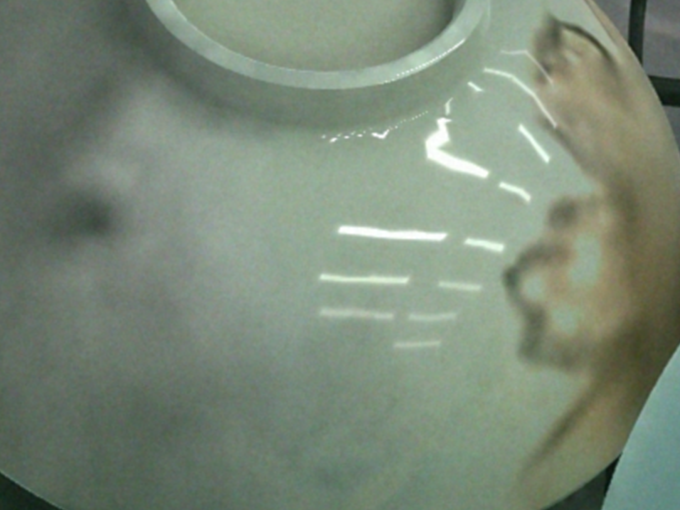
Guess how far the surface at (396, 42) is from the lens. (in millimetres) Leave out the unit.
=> 596
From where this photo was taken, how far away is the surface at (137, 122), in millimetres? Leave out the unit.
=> 588
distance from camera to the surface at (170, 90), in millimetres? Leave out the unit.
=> 589
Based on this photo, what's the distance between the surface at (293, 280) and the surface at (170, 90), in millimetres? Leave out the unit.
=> 33
